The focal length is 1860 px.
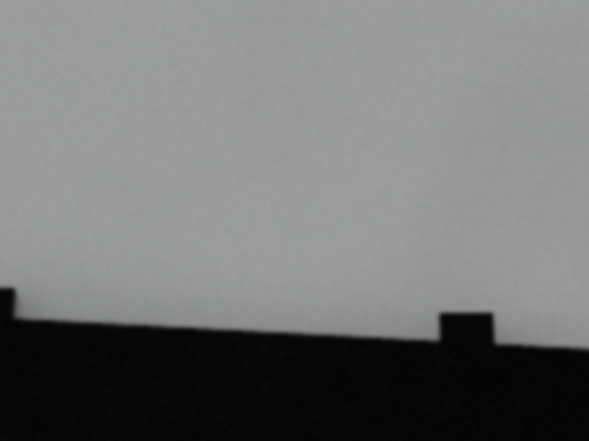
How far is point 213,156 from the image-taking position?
14.4cm

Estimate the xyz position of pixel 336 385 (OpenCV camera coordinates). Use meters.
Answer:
(0.003, 0.012, 0.135)

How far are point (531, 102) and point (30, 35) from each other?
4.0cm

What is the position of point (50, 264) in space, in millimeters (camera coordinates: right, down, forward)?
(-19, 3, 141)

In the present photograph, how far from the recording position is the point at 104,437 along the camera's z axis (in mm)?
134

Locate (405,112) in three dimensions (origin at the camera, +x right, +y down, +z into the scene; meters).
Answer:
(0.009, -0.008, 0.145)

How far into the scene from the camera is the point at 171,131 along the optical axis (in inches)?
5.71

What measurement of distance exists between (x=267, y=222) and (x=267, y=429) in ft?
0.056

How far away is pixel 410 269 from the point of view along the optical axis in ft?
0.462

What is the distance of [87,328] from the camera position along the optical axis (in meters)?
0.137

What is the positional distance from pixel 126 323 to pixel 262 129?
0.019 meters

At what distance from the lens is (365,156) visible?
0.473ft

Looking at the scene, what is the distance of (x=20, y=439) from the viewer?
0.438 feet

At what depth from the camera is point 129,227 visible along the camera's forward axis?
5.60 inches

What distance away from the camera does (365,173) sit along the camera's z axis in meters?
0.144

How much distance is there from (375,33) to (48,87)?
0.086 ft

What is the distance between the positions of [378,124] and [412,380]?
0.071 ft
